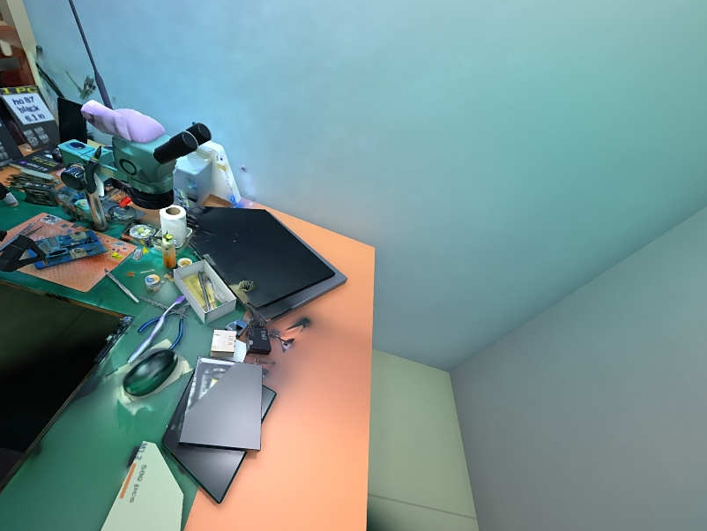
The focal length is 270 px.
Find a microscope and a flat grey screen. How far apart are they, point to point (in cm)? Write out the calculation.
Microscope: at (135, 171), depth ~ 57.8 cm
Flat grey screen: at (213, 390), depth ~ 55.9 cm
Difference in the image plane ~ 49.0 cm
Depth difference = 57.8 - 55.9 = 1.9 cm
Straight-line distance = sqrt(difference in the image plane**2 + depth difference**2) = sqrt(49.0**2 + 1.9**2) = 49.0 cm
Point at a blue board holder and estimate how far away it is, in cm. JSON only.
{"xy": [63, 253], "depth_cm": 65.7}
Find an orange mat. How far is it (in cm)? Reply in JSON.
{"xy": [85, 268], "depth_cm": 66.9}
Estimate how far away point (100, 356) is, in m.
0.56
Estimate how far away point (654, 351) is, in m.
0.89
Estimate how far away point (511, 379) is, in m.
1.35
